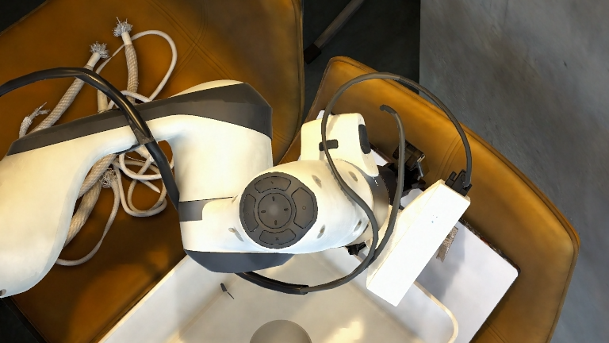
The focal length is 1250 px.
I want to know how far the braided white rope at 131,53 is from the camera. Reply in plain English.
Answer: Close to 5.7 feet.
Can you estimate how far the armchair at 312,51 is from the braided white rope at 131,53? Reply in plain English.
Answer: Around 2.7 feet.
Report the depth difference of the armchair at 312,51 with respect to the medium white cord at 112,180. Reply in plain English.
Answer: Estimated 2.8 feet.
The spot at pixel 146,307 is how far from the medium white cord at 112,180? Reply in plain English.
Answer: They're about 0.9 feet apart.
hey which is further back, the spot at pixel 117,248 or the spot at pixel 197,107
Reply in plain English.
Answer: It would be the spot at pixel 117,248.
